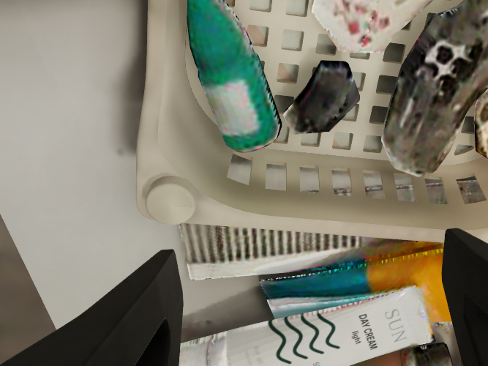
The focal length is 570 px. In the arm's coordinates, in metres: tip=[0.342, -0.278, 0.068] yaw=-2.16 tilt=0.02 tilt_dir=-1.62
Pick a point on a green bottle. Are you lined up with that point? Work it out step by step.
Green bottle: pixel (249, 121)
Where the gripper would land: (286, 66)
Offset right in the image: about -0.016 m
Offset up in the image: about -0.012 m
Image right, in the arm's axes = (cos(yaw), sin(yaw)) = (cos(-2.16), sin(-2.16)) = (-0.556, -0.831)
Image up, in the arm's axes = (-sin(yaw), cos(yaw)) = (0.831, -0.556)
Move = offset right * image right + offset up * image up = -0.016 * (-0.556, -0.831) + (-0.012) * (0.831, -0.556) = (-0.001, 0.020) m
Goal = tip + move = (0.342, -0.278) + (-0.001, 0.020) = (0.341, -0.258) m
Length of the move = sqrt((-0.001)^2 + 0.020^2) = 0.02002 m
Lined up (within 0.02 m)? 0.02002 >= 0.02, so no
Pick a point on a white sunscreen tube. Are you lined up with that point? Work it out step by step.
White sunscreen tube: pixel (242, 364)
Where the gripper would land: (286, 66)
Offset right in the image: about -0.031 m
Offset up in the image: about -0.134 m
Image right, in the arm's axes = (cos(yaw), sin(yaw)) = (cos(-2.16), sin(-2.16)) = (-0.556, -0.831)
Image up, in the arm's axes = (-sin(yaw), cos(yaw)) = (0.831, -0.556)
Move = offset right * image right + offset up * image up = -0.031 * (-0.556, -0.831) + (-0.134) * (0.831, -0.556) = (-0.094, 0.100) m
Goal = tip + move = (0.342, -0.278) + (-0.094, 0.100) = (0.248, -0.178) m
Length of the move = sqrt((-0.094)^2 + 0.100^2) = 0.137 m
Lined up (within 0.02 m)? 0.137 >= 0.02, so no
